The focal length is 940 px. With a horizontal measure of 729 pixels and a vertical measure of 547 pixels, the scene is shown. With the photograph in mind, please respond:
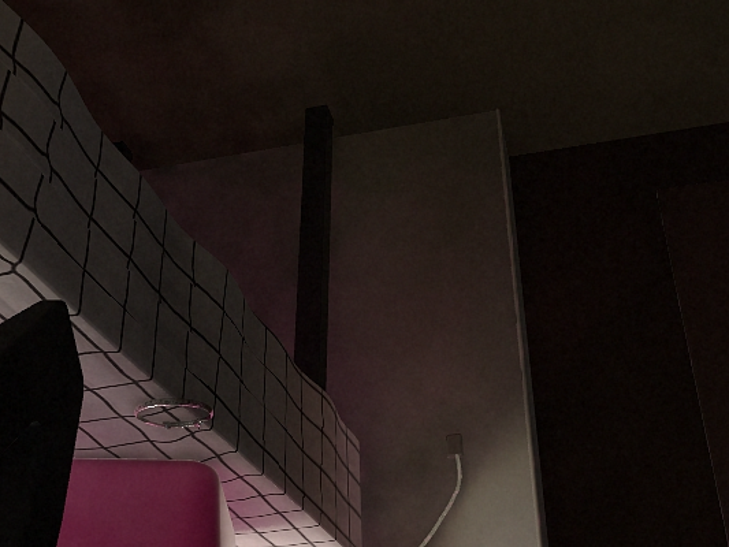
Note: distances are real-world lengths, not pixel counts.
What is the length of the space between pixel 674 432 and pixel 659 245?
0.985ft

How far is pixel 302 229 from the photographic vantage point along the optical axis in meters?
1.355

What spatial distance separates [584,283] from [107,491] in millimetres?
897

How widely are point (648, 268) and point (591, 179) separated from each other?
0.621 ft

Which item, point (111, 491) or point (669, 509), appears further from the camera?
point (669, 509)

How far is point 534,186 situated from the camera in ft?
5.043

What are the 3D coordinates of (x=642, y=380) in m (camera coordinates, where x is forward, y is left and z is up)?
(1.319, -0.388, -0.150)

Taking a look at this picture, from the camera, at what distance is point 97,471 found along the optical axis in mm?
720

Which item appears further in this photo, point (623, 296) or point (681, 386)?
point (623, 296)

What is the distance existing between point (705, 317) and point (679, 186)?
9.11 inches

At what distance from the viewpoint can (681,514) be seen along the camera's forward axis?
3.978ft

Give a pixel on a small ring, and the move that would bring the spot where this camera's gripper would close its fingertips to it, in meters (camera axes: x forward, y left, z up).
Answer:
(162,399), offset (0.524, 0.147, -0.078)

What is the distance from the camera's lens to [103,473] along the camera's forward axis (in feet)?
2.358

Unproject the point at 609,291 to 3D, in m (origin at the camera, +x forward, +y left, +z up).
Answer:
(1.404, -0.364, -0.027)

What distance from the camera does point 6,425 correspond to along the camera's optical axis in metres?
0.091

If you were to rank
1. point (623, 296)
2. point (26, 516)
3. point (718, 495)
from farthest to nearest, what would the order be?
point (623, 296), point (718, 495), point (26, 516)

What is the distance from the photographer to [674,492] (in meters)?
1.229

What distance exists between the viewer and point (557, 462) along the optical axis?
1.289 m
